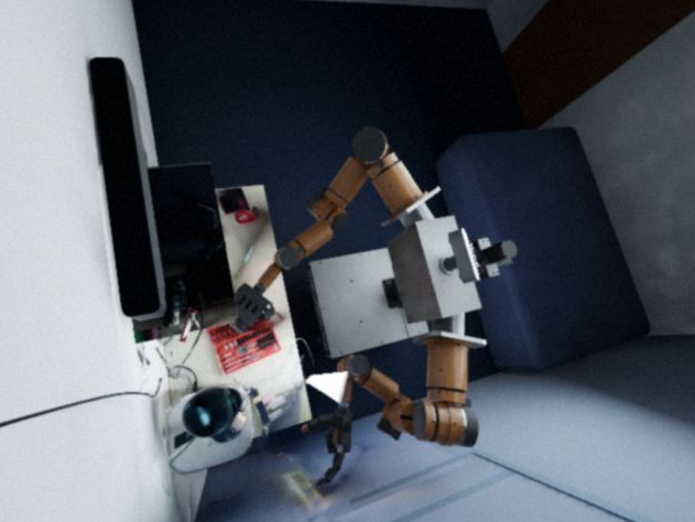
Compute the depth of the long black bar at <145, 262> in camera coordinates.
~3.2 feet
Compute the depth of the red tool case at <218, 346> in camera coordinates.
~4.8 feet
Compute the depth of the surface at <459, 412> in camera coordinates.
~3.9 feet
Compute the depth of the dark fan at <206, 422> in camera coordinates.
~3.5 feet
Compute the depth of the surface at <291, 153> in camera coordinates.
~8.5 feet
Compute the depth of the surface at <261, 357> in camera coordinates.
~4.9 feet
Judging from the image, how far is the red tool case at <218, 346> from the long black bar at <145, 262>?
~2.0 feet
